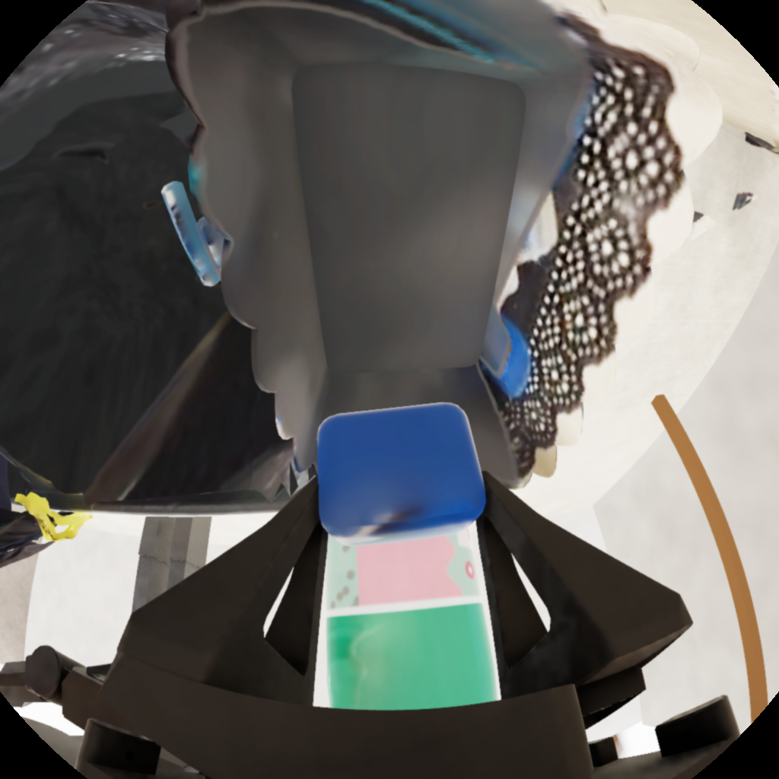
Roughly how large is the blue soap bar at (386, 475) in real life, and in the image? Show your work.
Actual size ≈ 4.9 cm
Edges: (318, 483), (479, 465)
Apparent size = sqrt((479 - 318)^2 + (483 - 465)^2) = 162 px
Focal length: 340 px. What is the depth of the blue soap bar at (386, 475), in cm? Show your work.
Distance from the camera = focal length * actual size / apparent size = 340 * 4.9 / 162 = 10.3 cm
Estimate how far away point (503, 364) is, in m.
0.168
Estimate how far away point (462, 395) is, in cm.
18.6
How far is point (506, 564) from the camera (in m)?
0.088
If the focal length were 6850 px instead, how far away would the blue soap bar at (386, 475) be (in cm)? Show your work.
Distance from the camera = focal length * actual size / apparent size = 6850 * 4.9 / 162 = 207.2 cm
